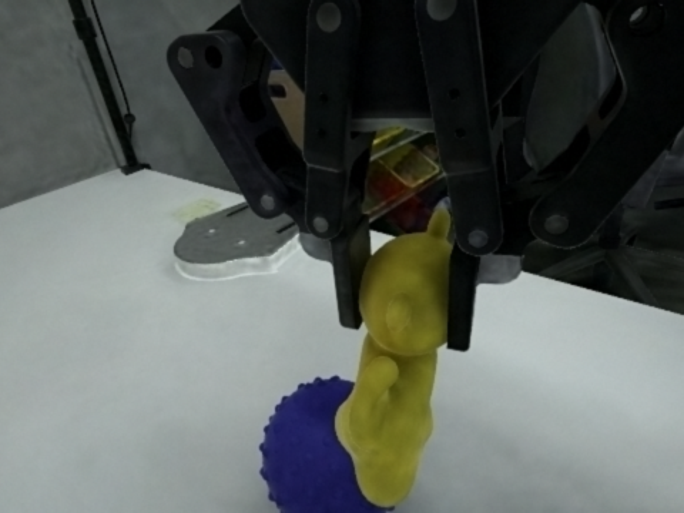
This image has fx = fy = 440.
measured depth of the yellow sticky note at (200, 205) (cm)	74
depth to the yellow toy animal at (394, 285) (cm)	14
viewer distance to the point at (309, 325) (cm)	43
the point at (664, 235) distance from viewpoint (cm)	169
